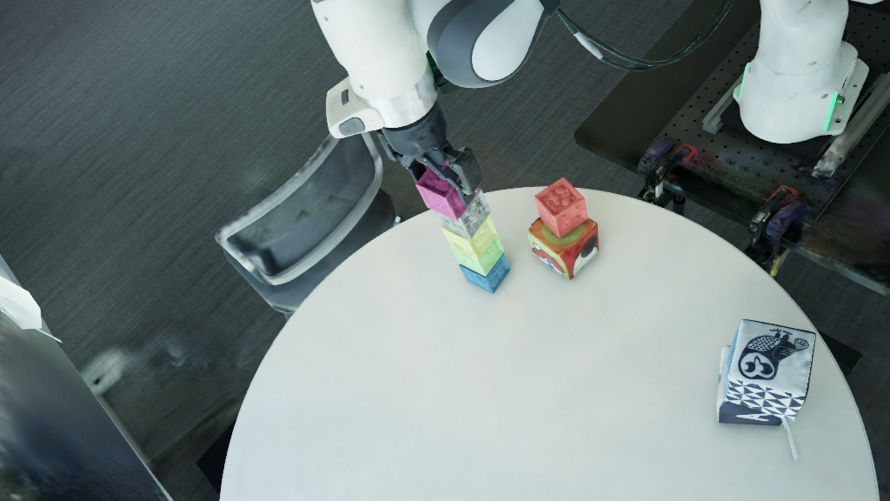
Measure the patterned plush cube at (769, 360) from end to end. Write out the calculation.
Physical size ≈ 10.7 cm
Opposite edges: (760, 411), (777, 324)
Size in the image = √((777 - 760)² + (411 - 324)²) = 89 px
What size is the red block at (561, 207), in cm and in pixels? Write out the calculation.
Physical size ≈ 7.5 cm
Opposite edges: (548, 187), (575, 227)
Size in the image = √((575 - 548)² + (227 - 187)²) = 48 px
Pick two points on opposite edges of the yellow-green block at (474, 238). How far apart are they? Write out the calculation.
Physical size ≈ 7.4 cm
Opposite edges: (451, 245), (497, 233)
Size in the image = √((497 - 451)² + (245 - 233)²) = 48 px
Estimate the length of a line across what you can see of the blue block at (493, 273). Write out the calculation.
Physical size ≈ 7.1 cm
Opposite edges: (467, 280), (509, 270)
Size in the image = √((509 - 467)² + (280 - 270)²) = 43 px
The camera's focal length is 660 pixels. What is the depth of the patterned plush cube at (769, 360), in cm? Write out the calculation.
Distance from the camera = focal length · physical size / size in the image = 660 · 10.7 / 89 = 79.3 cm
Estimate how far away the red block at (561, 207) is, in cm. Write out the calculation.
Distance from the camera = focal length · physical size / size in the image = 660 · 7.5 / 48 = 103.1 cm
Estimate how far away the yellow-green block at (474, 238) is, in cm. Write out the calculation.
Distance from the camera = focal length · physical size / size in the image = 660 · 7.4 / 48 = 101.8 cm
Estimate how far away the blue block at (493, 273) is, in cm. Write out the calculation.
Distance from the camera = focal length · physical size / size in the image = 660 · 7.1 / 43 = 109.0 cm
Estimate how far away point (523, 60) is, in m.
0.625
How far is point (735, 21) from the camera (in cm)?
131.2
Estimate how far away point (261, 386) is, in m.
1.116
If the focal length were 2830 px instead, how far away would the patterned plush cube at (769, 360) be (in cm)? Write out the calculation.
Distance from the camera = focal length · physical size / size in the image = 2830 · 10.7 / 89 = 340.2 cm
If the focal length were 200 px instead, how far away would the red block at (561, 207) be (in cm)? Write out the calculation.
Distance from the camera = focal length · physical size / size in the image = 200 · 7.5 / 48 = 31.2 cm
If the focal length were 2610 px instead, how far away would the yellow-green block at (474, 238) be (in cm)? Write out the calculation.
Distance from the camera = focal length · physical size / size in the image = 2610 · 7.4 / 48 = 402.4 cm
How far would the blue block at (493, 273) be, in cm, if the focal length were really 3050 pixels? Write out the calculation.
Distance from the camera = focal length · physical size / size in the image = 3050 · 7.1 / 43 = 503.6 cm
